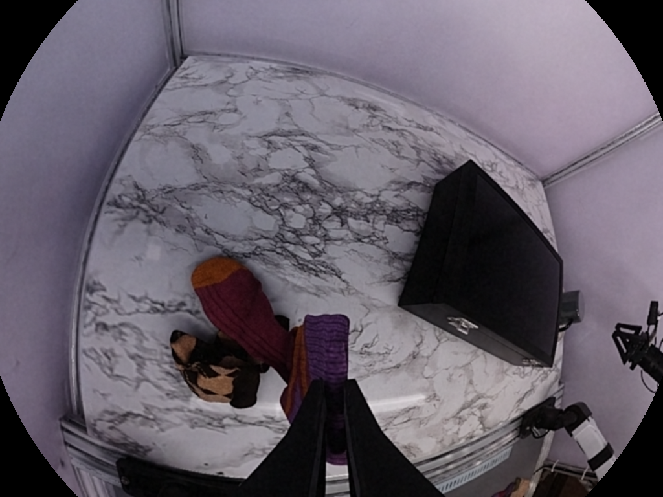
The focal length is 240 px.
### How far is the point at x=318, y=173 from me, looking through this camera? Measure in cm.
35.1

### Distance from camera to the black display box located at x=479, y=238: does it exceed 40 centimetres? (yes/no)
No

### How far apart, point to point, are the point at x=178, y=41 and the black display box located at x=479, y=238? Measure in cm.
67.3

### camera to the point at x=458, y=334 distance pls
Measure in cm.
33.3

